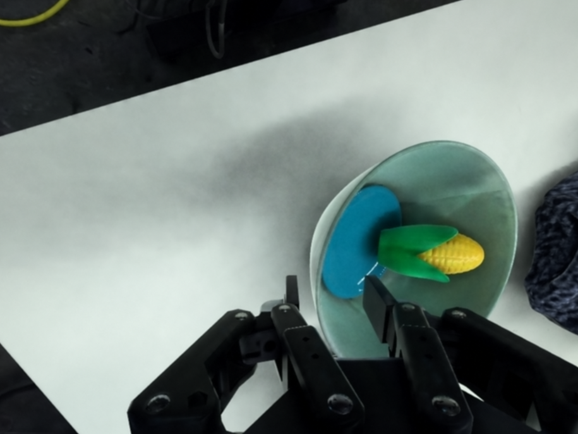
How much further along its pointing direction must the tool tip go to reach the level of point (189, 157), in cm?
6.2 cm
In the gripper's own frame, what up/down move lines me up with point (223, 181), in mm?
56 mm up
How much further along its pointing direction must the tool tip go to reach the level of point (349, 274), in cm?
8.3 cm
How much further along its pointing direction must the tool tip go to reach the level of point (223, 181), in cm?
6.9 cm
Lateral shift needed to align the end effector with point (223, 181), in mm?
73 mm left
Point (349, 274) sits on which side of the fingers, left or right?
right
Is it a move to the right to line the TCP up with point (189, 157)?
no
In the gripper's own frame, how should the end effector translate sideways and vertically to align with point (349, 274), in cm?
3.1 cm right, 2.6 cm down
